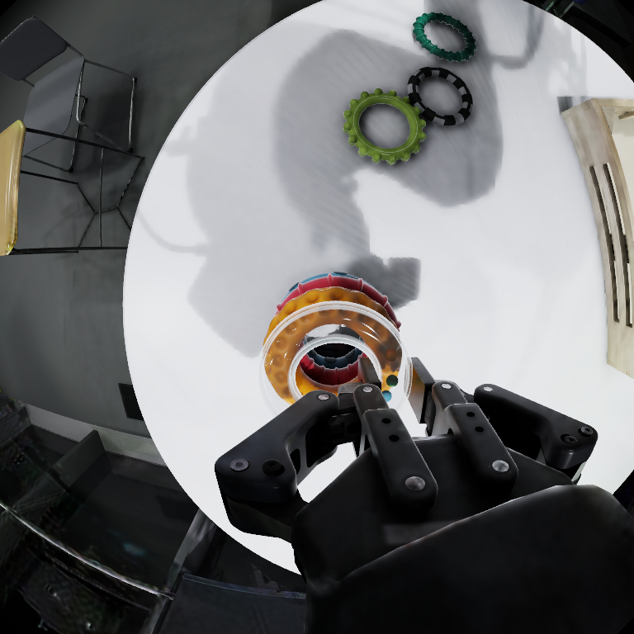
Q1. Camera distance of the yellow chair seen at (10,206)?
A1. around 520mm

Q2. Assess if the surface at (267,438) is at a larger distance from the camera than the surface at (614,399). Yes or no?
A2. no

Q3. If I drew a straight line from the yellow chair seen at (10,206) to the surface at (614,399), how long would it be?
A3. around 1435mm

Q4. Find the real distance, not the image one, between the surface at (267,438) and the clear ring seen at (280,364).
A4. around 59mm

Q5. Distance of the clear ring seen at (280,364) from the lens?
A5. around 145mm

Q6. How far does the camera sit from the grey chair seen at (54,102)?
A6. around 723mm

Q7. Which has more distance from the camera: the surface at (428,392) or the dark green ring seen at (420,23)?
A7. the dark green ring seen at (420,23)

Q8. is the surface at (465,329) closer than 200mm to the camera
Yes or no?
A8. no

